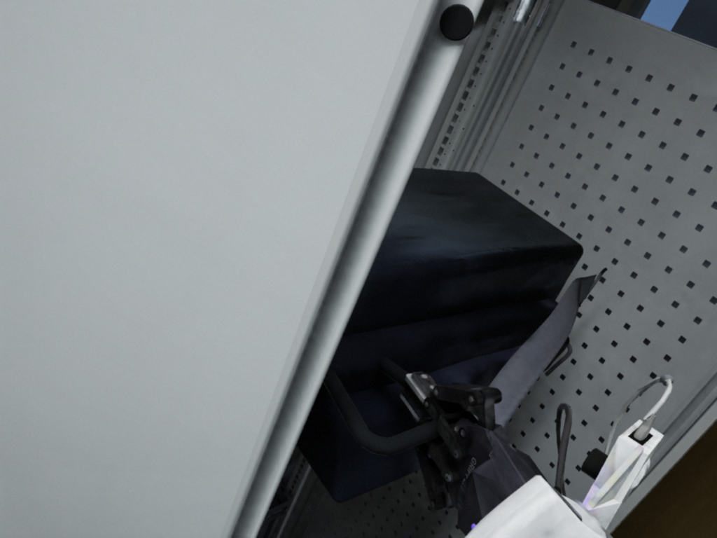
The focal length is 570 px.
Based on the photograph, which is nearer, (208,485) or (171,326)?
(171,326)

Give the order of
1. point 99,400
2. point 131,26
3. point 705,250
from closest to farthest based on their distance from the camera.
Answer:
point 131,26
point 99,400
point 705,250

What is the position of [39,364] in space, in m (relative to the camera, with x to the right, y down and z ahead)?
(-0.197, 0.059, 0.350)

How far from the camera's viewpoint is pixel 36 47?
0.840 ft

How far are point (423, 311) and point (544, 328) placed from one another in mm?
181

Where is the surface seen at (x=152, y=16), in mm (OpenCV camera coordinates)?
(-89, -109, 247)

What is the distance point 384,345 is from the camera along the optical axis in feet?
1.89

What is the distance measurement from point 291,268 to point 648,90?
80.2cm

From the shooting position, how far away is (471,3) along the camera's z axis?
0.25 m

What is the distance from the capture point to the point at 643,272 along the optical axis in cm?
90.4

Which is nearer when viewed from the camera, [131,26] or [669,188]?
[131,26]

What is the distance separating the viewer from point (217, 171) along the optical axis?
11.03 inches

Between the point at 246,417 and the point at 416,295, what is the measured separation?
28.2 centimetres

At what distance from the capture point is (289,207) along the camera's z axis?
28.8 centimetres

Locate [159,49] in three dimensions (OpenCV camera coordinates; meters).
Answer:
(-0.089, -0.098, 0.253)

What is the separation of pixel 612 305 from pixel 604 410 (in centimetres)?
18.1

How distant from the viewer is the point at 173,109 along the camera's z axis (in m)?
0.27

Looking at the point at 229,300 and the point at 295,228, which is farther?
the point at 229,300

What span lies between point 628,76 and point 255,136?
2.722 ft

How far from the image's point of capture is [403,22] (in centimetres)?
24.2

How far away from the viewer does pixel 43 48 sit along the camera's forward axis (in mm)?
256

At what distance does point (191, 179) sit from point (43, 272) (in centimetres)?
10.8

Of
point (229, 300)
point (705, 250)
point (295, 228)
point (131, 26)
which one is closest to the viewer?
point (131, 26)
